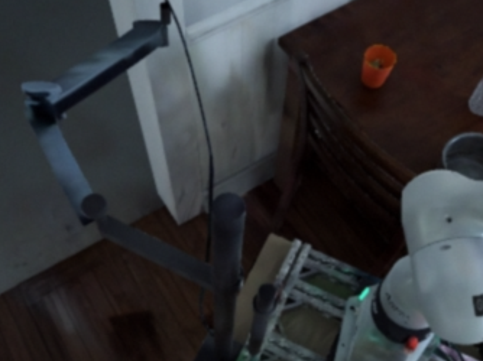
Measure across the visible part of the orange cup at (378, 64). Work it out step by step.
True size ≈ 10.0 cm
Edges: (375, 88), (381, 46)
Size in the image = √((381 − 375)² + (88 − 46)²) = 42 px
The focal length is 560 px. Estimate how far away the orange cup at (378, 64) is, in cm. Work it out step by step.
Depth = focal length × true size / size in the image = 560 × 10.0 / 42 = 133.3 cm
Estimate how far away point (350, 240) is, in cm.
206.8
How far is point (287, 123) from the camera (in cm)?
179.6
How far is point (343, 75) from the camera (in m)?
1.432
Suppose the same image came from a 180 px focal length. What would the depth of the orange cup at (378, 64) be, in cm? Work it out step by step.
Depth = focal length × true size / size in the image = 180 × 10.0 / 42 = 42.9 cm
